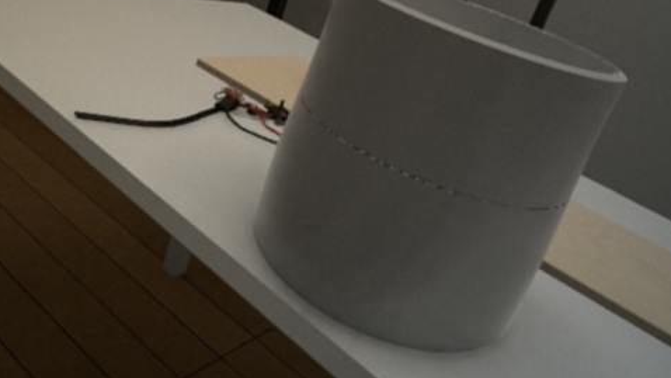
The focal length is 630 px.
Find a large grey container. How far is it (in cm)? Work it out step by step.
Location: (440, 248)
Edge pixels: (287, 117), (559, 223)
Span in the image = √((559 − 287)² + (223 − 117)²) = 292 px
Actual span ≈ 22.6 cm
Distance = focal length × actual span ÷ span in the image = 630 × 22.6 ÷ 292 = 48.8 cm
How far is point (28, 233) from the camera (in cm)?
161.3
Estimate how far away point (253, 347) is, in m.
1.492
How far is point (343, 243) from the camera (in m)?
0.464
